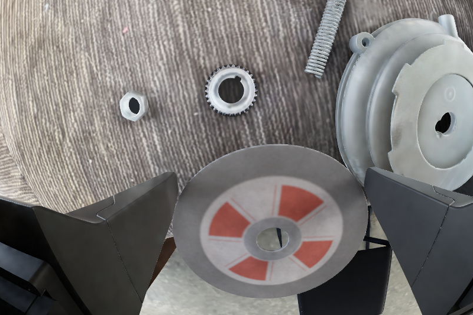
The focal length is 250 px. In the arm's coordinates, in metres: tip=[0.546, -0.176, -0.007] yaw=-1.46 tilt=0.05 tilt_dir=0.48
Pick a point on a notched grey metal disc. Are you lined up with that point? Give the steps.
Notched grey metal disc: at (413, 88)
Where the gripper would land: (265, 143)
Gap right in the picture: about 0.085 m
Gap up in the picture: about 0.041 m
Picture right, in the arm's axes = (cos(yaw), sin(yaw)) = (cos(-1.46), sin(-1.46)) = (0.111, -0.994)
Picture up, in the arm's axes = (-sin(yaw), cos(yaw)) = (0.994, 0.111)
Move = gap right * picture right + gap up * picture up = 0.085 * (0.111, -0.994) + 0.041 * (0.994, 0.111) = (0.050, -0.080) m
Target = tip + move = (0.546, -0.176) + (0.050, -0.080) = (0.596, -0.256) m
Length of the move = sqrt(0.050^2 + (-0.080)^2) = 0.094 m
Lined up (within 0.02 m)? 0.094 >= 0.02, so no
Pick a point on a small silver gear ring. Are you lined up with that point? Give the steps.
Small silver gear ring: at (233, 100)
Where the gripper would land: (265, 143)
Gap right in the picture: about -0.020 m
Gap up in the picture: about 0.028 m
Picture right, in the arm's axes = (cos(yaw), sin(yaw)) = (cos(-1.46), sin(-1.46)) = (0.111, -0.994)
Picture up, in the arm's axes = (-sin(yaw), cos(yaw)) = (0.994, 0.111)
Move = gap right * picture right + gap up * picture up = -0.020 * (0.111, -0.994) + 0.028 * (0.994, 0.111) = (0.026, 0.023) m
Target = tip + move = (0.546, -0.176) + (0.026, 0.023) = (0.572, -0.153) m
Length of the move = sqrt(0.026^2 + 0.023^2) = 0.035 m
Lined up (within 0.02 m)? 0.035 >= 0.02, so no
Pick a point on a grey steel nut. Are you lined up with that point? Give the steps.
Grey steel nut: at (136, 110)
Where the gripper would land: (265, 143)
Gap right in the picture: about -0.092 m
Gap up in the picture: about 0.022 m
Picture right, in the arm's axes = (cos(yaw), sin(yaw)) = (cos(-1.46), sin(-1.46)) = (0.111, -0.994)
Picture up, in the arm's axes = (-sin(yaw), cos(yaw)) = (0.994, 0.111)
Move = gap right * picture right + gap up * picture up = -0.092 * (0.111, -0.994) + 0.022 * (0.994, 0.111) = (0.012, 0.094) m
Target = tip + move = (0.546, -0.176) + (0.012, 0.094) = (0.558, -0.082) m
Length of the move = sqrt(0.012^2 + 0.094^2) = 0.095 m
Lined up (within 0.02 m)? 0.095 >= 0.02, so no
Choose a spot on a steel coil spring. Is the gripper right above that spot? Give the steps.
Steel coil spring: at (326, 35)
Where the gripper would land: (265, 143)
Gap right in the picture: about 0.040 m
Gap up in the picture: about 0.071 m
Picture right, in the arm's axes = (cos(yaw), sin(yaw)) = (cos(-1.46), sin(-1.46)) = (0.111, -0.994)
Picture up, in the arm's axes = (-sin(yaw), cos(yaw)) = (0.994, 0.111)
Move = gap right * picture right + gap up * picture up = 0.040 * (0.111, -0.994) + 0.071 * (0.994, 0.111) = (0.075, -0.032) m
Target = tip + move = (0.546, -0.176) + (0.075, -0.032) = (0.621, -0.208) m
Length of the move = sqrt(0.075^2 + (-0.032)^2) = 0.082 m
Lined up (within 0.02 m)? 0.082 >= 0.02, so no
